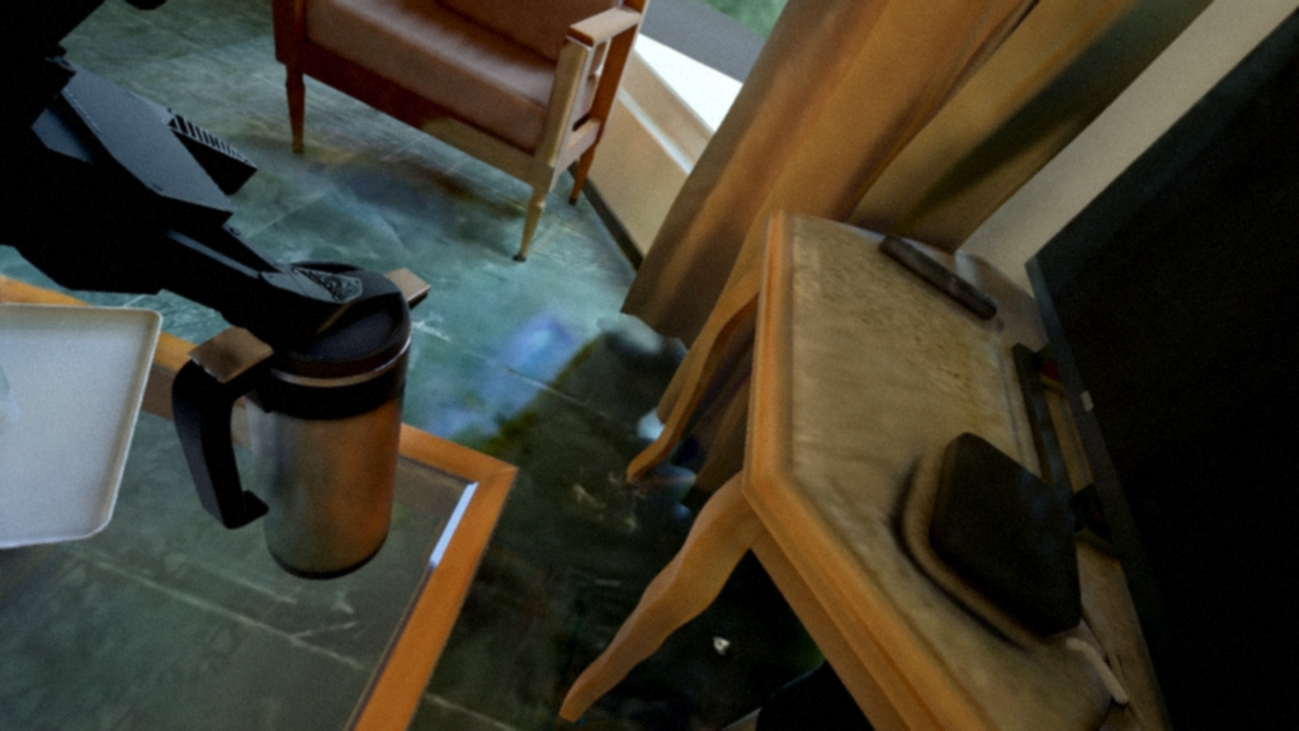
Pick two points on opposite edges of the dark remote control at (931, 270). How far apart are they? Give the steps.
True size ≈ 17.5 cm
Endpoints: (882, 238), (995, 313)
Apparent size = √((995 − 882)² + (313 − 238)²) = 136 px
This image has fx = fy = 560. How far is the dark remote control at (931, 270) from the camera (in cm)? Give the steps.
Distance from the camera = focal length × true size ÷ apparent size = 560 × 17.5 ÷ 136 = 72.1 cm
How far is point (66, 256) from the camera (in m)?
0.21
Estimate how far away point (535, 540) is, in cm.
103.6
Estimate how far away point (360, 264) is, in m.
1.35
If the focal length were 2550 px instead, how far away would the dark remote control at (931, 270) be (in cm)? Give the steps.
Distance from the camera = focal length × true size ÷ apparent size = 2550 × 17.5 ÷ 136 = 328.1 cm
